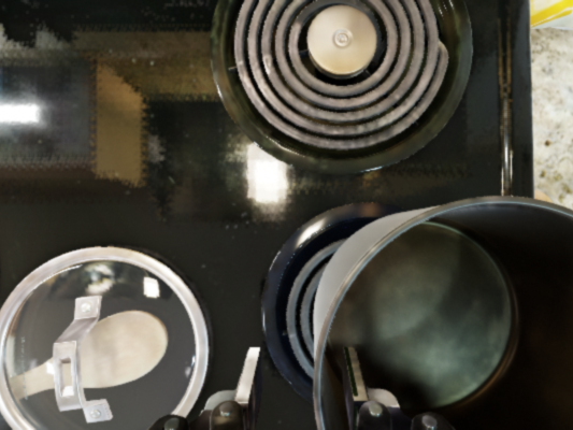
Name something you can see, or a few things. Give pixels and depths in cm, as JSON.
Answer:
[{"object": "stove burner coil", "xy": [310, 295], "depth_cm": 24.9}]

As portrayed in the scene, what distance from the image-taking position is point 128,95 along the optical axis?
0.28 meters

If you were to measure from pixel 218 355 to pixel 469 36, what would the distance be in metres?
0.36

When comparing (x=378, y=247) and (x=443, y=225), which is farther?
(x=443, y=225)

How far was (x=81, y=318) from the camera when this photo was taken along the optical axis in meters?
0.25

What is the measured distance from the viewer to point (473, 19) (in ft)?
0.85

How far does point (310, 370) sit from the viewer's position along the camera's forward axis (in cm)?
24.7

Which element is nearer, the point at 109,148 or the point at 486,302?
the point at 486,302

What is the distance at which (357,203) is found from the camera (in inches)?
10.25

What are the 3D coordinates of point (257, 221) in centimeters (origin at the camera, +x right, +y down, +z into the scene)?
(-2.5, 0.6, 26.8)

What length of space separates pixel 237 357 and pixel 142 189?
0.17m

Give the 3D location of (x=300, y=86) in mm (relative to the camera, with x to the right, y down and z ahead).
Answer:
(13, -111, 257)

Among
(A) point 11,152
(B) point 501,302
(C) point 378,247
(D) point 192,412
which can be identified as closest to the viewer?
(C) point 378,247

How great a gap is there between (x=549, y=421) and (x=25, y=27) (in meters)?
0.52

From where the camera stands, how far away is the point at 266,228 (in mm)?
267

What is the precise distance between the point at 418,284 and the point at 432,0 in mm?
260

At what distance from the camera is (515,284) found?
22.8cm

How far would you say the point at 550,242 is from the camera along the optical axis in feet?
0.54
